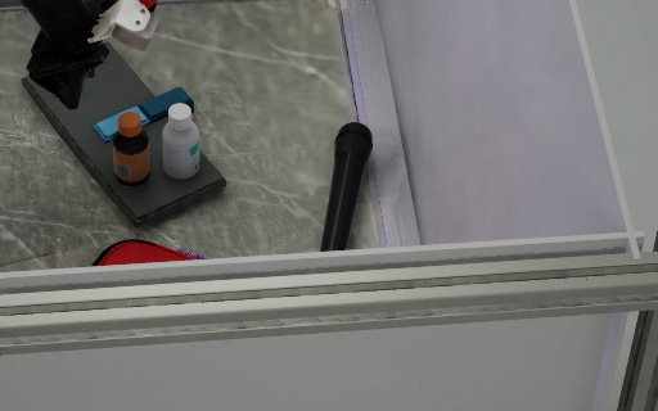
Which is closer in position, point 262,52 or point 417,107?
point 417,107

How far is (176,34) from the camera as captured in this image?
9.370 ft

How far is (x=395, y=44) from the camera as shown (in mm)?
2764

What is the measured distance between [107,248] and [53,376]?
0.939 meters

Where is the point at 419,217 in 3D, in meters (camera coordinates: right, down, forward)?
(0.111, 0.015, 2.653)

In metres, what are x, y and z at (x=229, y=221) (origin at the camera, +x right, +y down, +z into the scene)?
(-0.122, 0.020, 2.643)

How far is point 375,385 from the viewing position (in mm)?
1598

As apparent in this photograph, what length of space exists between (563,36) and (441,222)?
0.753 metres

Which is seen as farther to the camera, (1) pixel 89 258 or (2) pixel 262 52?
(2) pixel 262 52

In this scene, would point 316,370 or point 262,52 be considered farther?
point 262,52

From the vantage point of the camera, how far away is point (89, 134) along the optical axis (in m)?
2.698

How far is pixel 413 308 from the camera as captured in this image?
1.464m

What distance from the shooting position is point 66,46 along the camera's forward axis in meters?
2.449

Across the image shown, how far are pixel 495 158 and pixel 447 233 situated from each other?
0.355m

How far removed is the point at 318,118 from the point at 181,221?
0.244m

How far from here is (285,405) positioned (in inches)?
63.15

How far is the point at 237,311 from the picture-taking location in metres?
1.447
